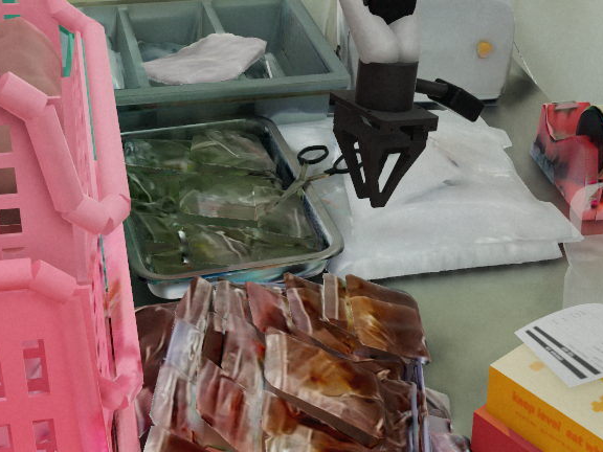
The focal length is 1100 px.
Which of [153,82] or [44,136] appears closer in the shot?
[44,136]

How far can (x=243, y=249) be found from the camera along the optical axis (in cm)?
113.3

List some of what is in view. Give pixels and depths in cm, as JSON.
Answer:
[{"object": "black handled scissors", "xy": [304, 164], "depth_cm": 123.0}, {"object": "brown sachet", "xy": [331, 374], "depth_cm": 92.6}, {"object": "pink storage container", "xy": [45, 306], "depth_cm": 62.1}]

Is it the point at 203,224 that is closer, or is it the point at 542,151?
the point at 203,224

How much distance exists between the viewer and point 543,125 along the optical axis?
1338mm

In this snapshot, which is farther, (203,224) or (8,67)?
(203,224)

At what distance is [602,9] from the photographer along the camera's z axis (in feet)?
5.701

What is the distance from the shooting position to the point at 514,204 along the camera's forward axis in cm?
121.1

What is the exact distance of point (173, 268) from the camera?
1117 millimetres

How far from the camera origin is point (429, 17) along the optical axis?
1.405 metres

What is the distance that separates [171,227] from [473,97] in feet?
1.133

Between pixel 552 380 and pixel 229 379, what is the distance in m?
0.267

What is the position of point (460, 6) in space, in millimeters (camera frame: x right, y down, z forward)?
(203, -281, 1400)

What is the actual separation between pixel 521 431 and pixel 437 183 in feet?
1.399

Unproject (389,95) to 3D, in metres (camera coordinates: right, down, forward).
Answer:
(0.082, -0.121, 1.020)

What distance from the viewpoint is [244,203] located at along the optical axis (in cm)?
118.3

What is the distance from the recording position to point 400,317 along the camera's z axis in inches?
39.44

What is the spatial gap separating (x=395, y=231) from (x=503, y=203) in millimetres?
135
